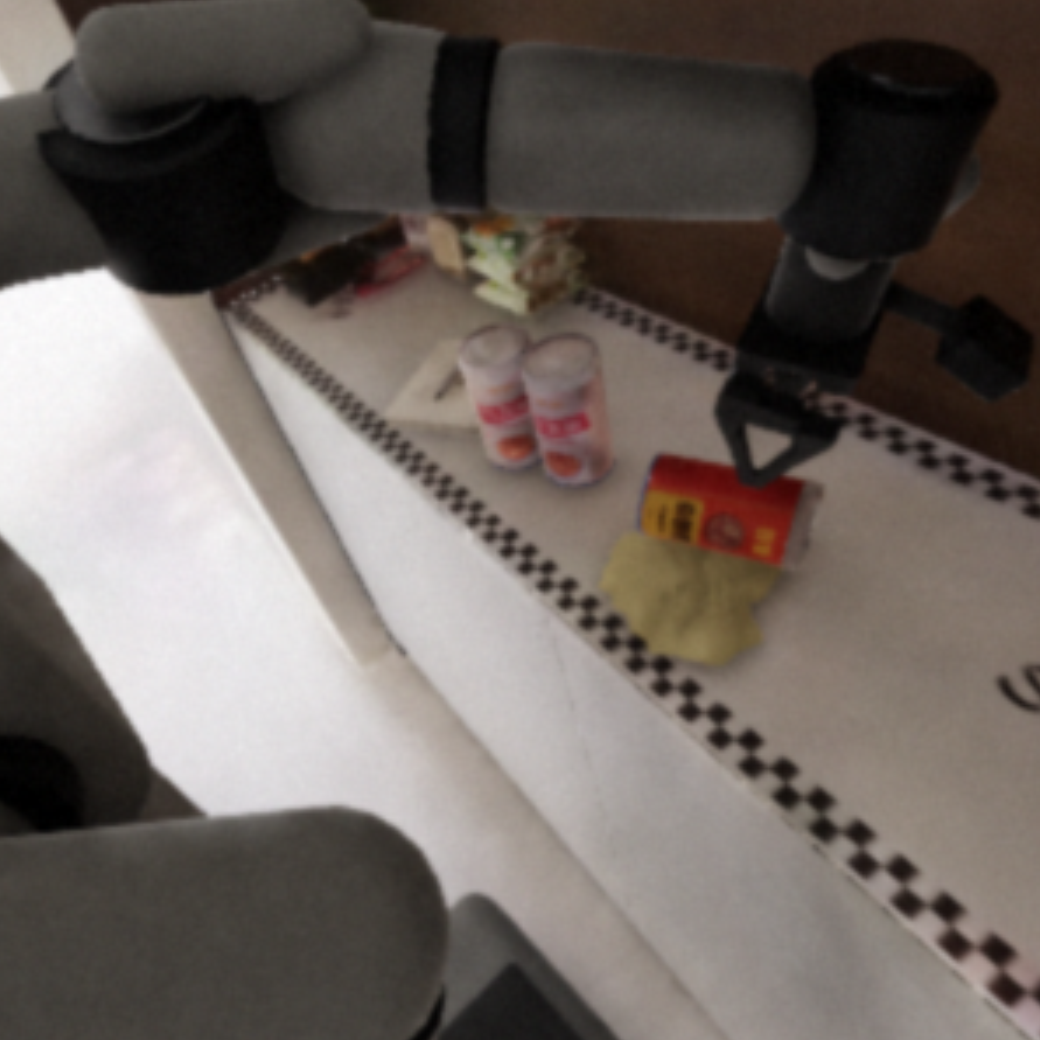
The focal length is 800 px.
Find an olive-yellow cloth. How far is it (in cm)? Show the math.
Pixel: (663, 597)
Edge pixels: (598, 582), (752, 618)
Size in the image = √((752 - 598)² + (618 - 582)²) = 158 px
Physical size ≈ 11.9 cm
Distance = focal length · physical size / size in the image = 800 · 11.9 / 158 = 60.3 cm
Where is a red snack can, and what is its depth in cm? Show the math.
Pixel: (688, 488)
Edge pixels: (641, 489), (790, 522)
Size in the image = √((790 - 641)² + (522 - 489)²) = 153 px
Physical size ≈ 10.6 cm
Distance = focal length · physical size / size in the image = 800 · 10.6 / 153 = 55.4 cm
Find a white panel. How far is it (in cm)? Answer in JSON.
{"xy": [663, 803], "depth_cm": 69.5}
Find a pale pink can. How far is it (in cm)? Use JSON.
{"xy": [572, 449], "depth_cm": 68.9}
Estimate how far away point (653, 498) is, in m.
0.592
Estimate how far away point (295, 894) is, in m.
0.228
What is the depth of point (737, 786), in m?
0.523
